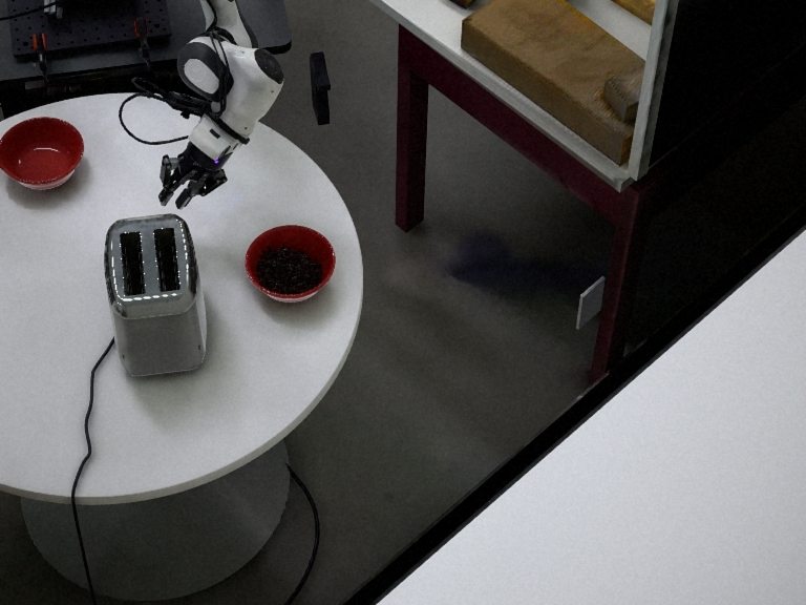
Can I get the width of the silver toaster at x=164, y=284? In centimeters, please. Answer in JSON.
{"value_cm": 16}
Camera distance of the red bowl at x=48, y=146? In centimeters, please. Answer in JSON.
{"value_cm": 343}
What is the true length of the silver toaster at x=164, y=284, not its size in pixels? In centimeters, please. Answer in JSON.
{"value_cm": 28}
